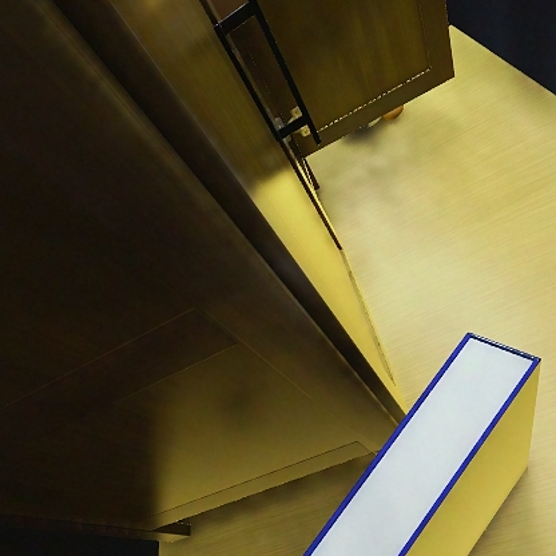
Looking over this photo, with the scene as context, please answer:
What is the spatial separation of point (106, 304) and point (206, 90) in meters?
0.108

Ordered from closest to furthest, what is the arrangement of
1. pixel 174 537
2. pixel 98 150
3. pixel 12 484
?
pixel 98 150 < pixel 12 484 < pixel 174 537

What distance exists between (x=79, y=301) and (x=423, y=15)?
0.639 m

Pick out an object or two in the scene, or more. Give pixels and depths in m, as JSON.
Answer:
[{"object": "blue book", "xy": [401, 499], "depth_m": 0.163}]

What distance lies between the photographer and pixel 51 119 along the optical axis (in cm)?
11.6

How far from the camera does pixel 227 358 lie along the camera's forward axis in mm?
206

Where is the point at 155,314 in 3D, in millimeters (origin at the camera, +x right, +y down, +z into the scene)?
(-55, 19, 175)

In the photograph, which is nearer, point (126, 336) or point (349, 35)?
point (126, 336)

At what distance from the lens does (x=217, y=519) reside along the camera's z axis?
46.1cm

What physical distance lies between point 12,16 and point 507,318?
49.2 cm

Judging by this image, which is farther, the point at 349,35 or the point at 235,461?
the point at 349,35

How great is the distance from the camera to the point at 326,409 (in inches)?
10.55

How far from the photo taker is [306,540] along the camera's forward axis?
1.284 ft

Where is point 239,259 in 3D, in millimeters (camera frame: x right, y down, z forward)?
(-15, -5, 158)

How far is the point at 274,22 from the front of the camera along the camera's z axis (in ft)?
1.930

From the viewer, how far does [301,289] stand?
0.606 feet

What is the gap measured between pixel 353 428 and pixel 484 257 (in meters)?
0.338

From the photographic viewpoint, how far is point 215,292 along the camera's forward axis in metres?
0.169
